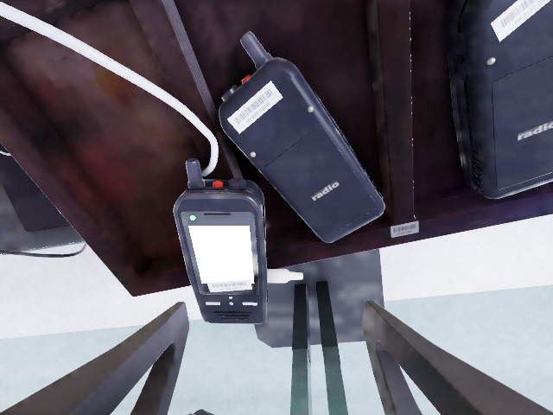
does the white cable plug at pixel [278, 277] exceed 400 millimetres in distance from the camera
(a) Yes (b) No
b

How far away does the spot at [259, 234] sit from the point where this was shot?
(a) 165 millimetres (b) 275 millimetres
a

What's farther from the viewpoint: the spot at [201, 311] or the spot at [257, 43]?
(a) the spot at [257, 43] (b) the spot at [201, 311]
b

